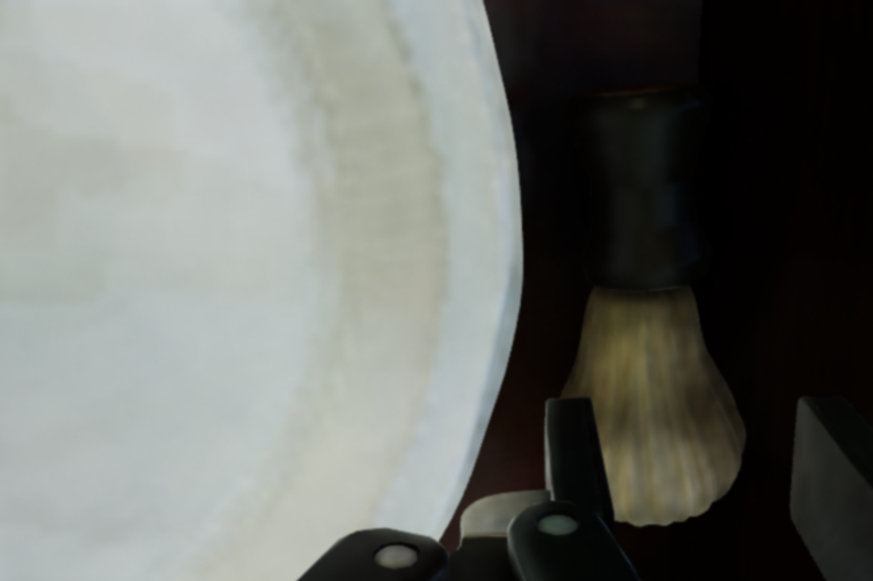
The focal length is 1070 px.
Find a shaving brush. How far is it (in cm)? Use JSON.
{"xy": [647, 393], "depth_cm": 25.9}
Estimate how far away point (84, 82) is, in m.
0.196
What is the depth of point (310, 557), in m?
0.227
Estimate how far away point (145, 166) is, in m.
0.204
